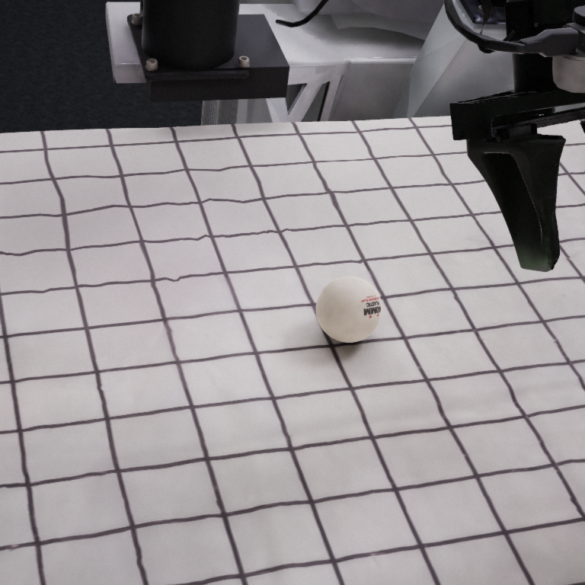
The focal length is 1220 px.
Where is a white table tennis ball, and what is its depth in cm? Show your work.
Position in the image: (359, 316)
Edges: (316, 309), (382, 309)
Size in the image = 382 - 316 = 66 px
Physical size ~ 4.0 cm
Depth = focal length * physical size / size in the image = 1220 * 4.0 / 66 = 73.9 cm
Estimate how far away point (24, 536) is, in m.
0.61
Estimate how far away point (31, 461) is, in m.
0.64
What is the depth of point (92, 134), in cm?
89.7
